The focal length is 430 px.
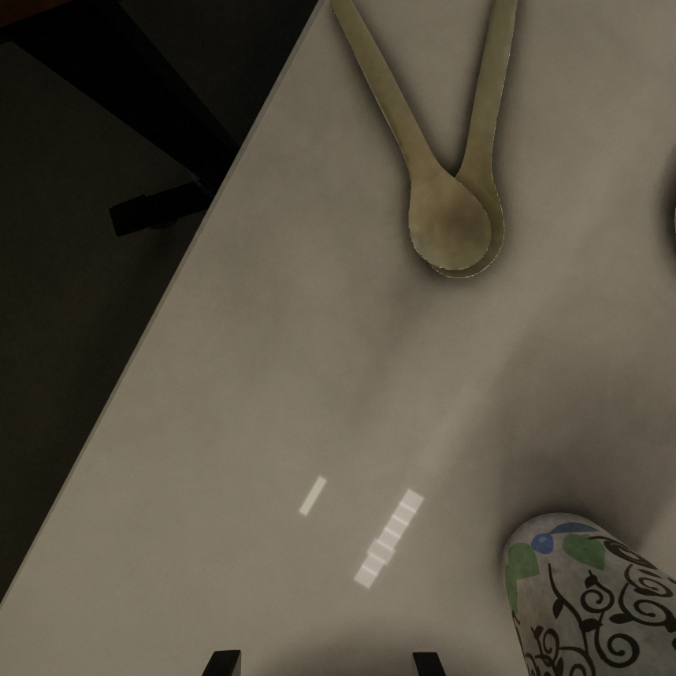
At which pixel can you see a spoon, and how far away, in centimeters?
(459,240), 20.0 centimeters

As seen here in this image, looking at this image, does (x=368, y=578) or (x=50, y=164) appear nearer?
(x=368, y=578)

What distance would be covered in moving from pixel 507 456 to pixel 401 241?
4.74 inches

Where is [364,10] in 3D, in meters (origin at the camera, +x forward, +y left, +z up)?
(0.204, -0.013, 0.160)

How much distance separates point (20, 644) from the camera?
0.806 ft

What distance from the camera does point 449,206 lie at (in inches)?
7.94

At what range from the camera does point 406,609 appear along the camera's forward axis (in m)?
0.225

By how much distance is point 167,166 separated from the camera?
3.642 feet

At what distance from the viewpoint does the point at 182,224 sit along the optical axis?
111.8 centimetres

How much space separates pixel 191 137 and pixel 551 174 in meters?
0.596

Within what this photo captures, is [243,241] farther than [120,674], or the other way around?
[120,674]

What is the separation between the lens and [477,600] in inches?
8.74

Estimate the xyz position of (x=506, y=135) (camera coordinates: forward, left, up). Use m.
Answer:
(0.203, -0.082, 0.098)

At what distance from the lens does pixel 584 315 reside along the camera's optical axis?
207 millimetres

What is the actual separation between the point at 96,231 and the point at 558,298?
48.35 inches

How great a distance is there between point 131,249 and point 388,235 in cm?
110.4

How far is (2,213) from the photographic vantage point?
1157mm

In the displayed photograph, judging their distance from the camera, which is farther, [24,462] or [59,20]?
[24,462]
